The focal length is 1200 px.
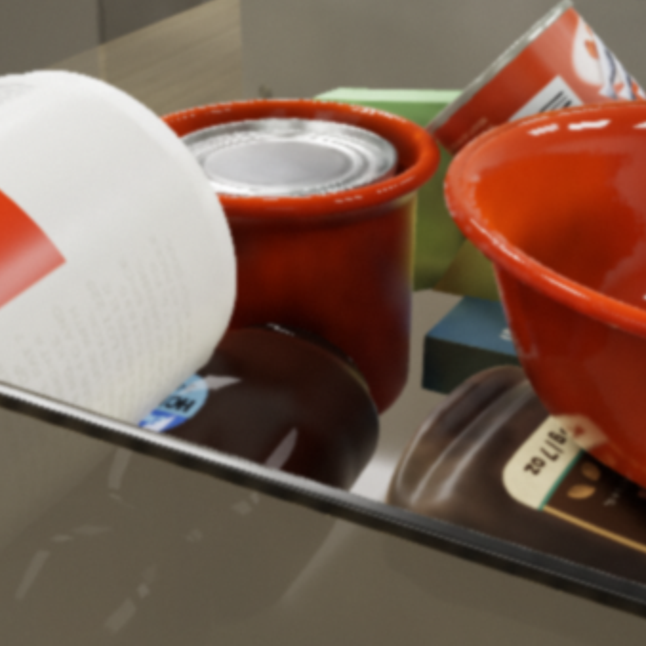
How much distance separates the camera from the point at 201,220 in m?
0.265

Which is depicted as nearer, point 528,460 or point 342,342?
point 528,460

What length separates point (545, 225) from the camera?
30.5 cm

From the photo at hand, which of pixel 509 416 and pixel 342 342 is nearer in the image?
pixel 509 416

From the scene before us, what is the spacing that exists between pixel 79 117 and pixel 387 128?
132 millimetres

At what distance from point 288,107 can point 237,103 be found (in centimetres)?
1.6

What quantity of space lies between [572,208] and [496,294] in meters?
0.081

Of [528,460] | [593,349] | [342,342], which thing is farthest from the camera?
[342,342]

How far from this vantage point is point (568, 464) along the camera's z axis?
0.268 metres

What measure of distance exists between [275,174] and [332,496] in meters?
0.220

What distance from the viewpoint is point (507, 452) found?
0.269 metres

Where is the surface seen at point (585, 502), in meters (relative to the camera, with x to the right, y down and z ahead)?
(0.057, 0.039, 0.257)

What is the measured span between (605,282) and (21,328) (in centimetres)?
16.4

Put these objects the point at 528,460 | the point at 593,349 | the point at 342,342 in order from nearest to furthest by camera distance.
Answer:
the point at 593,349 < the point at 528,460 < the point at 342,342

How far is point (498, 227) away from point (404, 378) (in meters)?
0.094

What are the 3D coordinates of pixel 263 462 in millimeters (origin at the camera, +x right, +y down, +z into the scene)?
(-13, 30, 262)

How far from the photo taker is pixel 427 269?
16.55 inches

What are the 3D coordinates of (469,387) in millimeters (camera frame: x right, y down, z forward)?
(36, 16, 295)

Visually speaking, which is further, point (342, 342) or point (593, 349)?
point (342, 342)

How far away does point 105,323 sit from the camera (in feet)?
0.780

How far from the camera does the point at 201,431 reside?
10.35 inches

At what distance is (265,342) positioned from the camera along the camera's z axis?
30.2cm

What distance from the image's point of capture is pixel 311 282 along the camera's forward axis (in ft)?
1.053
